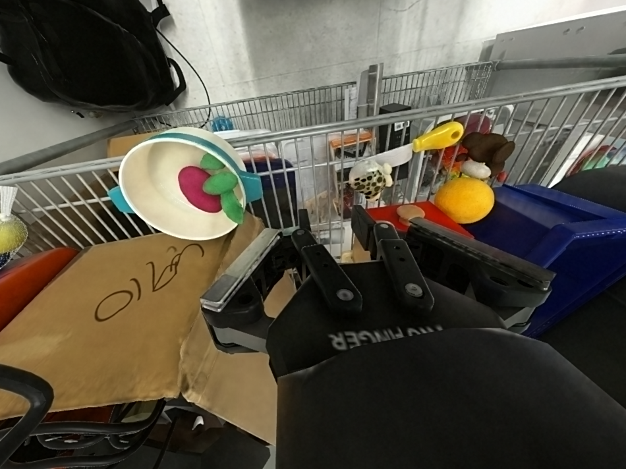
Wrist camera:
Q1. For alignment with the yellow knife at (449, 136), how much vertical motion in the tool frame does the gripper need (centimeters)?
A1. 5.7 cm up

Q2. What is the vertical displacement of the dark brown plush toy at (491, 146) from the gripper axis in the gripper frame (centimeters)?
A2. 4.5 cm up

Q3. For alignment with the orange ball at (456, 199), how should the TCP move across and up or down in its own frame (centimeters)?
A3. 19.1 cm right, 2.0 cm down

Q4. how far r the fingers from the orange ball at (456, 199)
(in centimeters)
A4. 21.3 cm

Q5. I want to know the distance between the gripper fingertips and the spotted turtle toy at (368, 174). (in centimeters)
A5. 12.1 cm

